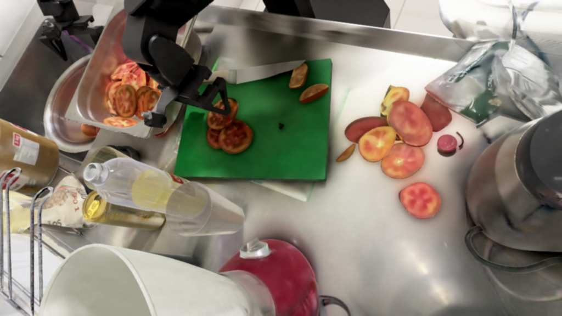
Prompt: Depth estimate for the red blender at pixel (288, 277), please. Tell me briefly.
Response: The camera is 45.9 cm from the red blender at pixel (288, 277).

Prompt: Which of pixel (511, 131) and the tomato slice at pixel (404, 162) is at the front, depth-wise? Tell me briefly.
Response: Pixel (511, 131) is closer to the camera.

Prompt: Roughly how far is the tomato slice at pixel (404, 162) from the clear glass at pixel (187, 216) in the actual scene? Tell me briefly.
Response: roughly 38.2 cm

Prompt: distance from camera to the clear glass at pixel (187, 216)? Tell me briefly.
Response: Roughly 55.7 cm.

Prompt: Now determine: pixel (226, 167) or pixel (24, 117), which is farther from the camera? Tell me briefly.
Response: Pixel (24, 117) is the more distant one.

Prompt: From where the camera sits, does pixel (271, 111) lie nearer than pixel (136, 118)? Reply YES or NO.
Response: YES

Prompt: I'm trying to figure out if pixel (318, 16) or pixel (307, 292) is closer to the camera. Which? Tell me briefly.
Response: Going with pixel (307, 292).

